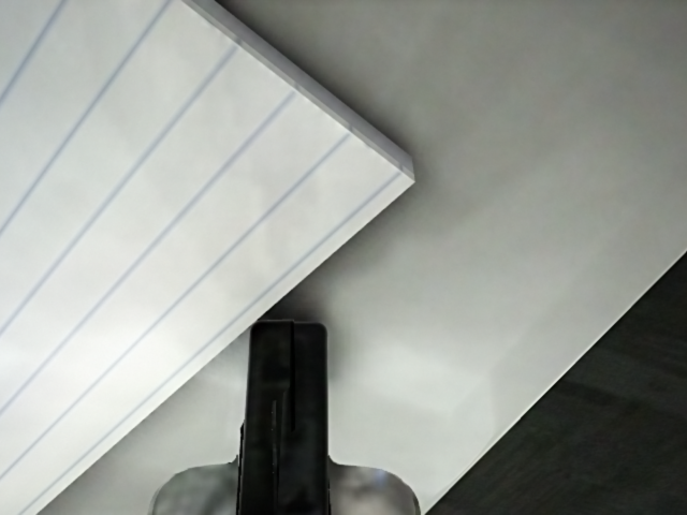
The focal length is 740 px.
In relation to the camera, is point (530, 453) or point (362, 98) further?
point (530, 453)

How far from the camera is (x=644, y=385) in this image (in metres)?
1.773

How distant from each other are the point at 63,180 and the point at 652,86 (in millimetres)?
76

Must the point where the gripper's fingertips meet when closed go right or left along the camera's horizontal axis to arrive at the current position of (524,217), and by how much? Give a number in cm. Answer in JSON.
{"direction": "right", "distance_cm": 3.5}

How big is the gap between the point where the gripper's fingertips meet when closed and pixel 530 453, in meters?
1.959

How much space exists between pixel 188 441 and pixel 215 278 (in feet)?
0.167

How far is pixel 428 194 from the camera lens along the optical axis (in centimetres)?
10.6

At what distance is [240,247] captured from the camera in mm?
103

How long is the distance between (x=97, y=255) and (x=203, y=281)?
1.5 cm

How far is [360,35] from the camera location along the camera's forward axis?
0.090m

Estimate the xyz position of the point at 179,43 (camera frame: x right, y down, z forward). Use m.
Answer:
(-0.019, -0.024, 0.084)

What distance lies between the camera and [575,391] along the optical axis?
1.786 meters

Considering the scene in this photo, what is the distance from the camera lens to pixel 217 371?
131mm

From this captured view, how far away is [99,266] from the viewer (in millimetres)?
106

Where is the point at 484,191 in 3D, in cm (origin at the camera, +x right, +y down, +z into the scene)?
(2.0, -0.9, 10.5)

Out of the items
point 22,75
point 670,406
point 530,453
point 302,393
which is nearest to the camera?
point 22,75

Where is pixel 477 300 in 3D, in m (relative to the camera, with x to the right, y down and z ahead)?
(0.021, 0.007, 0.119)

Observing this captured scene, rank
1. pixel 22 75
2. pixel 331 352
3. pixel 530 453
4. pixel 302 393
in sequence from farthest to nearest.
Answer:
pixel 530 453, pixel 331 352, pixel 302 393, pixel 22 75

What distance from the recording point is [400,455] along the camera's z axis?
0.147m

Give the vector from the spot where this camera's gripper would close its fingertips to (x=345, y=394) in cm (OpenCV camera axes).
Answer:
(0.9, 0.8, 0.8)

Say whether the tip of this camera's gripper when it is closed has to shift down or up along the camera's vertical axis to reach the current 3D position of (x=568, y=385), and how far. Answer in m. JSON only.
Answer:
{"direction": "down", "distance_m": 0.287}

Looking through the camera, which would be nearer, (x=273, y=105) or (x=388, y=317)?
(x=273, y=105)

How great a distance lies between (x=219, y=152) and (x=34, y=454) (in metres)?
0.078

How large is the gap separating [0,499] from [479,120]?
11.9cm

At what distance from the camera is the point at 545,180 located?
10.4 centimetres

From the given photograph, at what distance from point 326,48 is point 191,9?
0.059 feet

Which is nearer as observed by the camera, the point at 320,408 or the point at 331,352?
the point at 320,408
